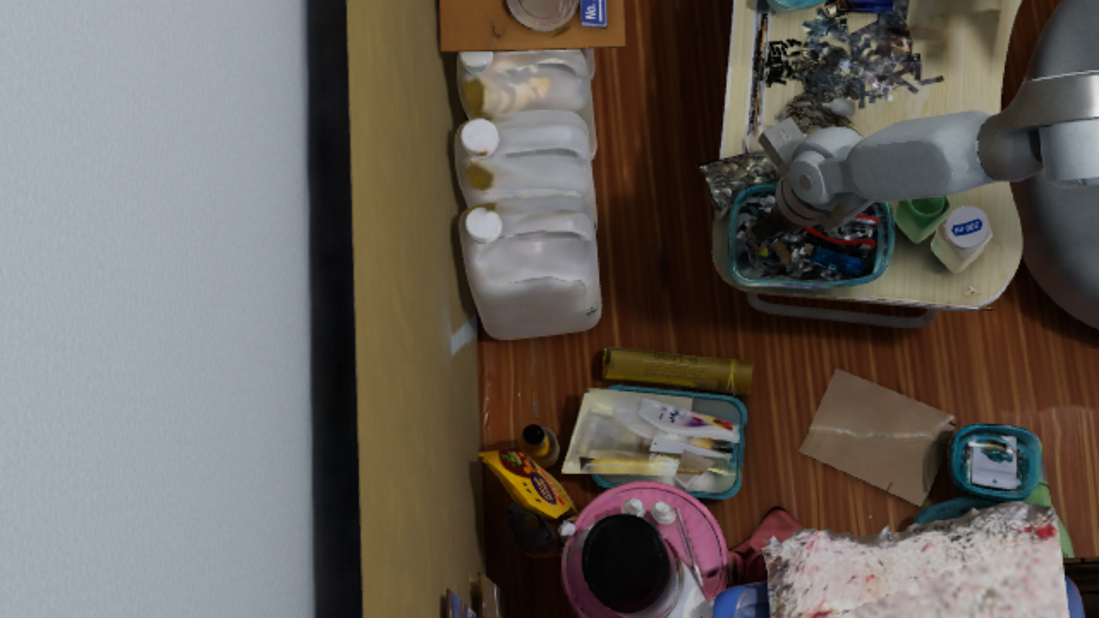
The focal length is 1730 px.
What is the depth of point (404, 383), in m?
1.87
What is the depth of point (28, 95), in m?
0.90
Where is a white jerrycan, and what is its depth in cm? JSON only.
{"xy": [531, 275], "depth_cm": 237.9}
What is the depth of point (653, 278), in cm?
265.1
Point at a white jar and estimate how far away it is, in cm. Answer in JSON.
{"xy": [945, 253], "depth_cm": 229.2}
